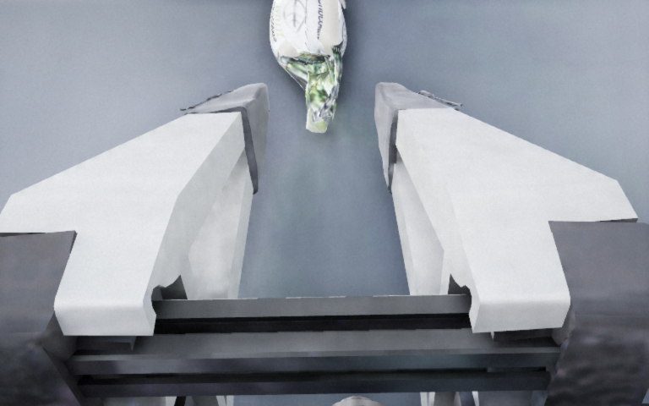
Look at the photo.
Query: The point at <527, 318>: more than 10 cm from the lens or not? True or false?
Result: False.
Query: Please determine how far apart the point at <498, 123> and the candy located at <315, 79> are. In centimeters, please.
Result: Around 5.2 cm, point to point.
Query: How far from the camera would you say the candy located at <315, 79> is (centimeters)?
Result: Roughly 17.7 cm from the viewpoint.
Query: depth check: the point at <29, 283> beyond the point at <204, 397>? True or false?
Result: False.
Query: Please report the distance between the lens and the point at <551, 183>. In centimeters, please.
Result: Somewhere near 9.4 cm.
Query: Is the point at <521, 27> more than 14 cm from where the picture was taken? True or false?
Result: True.
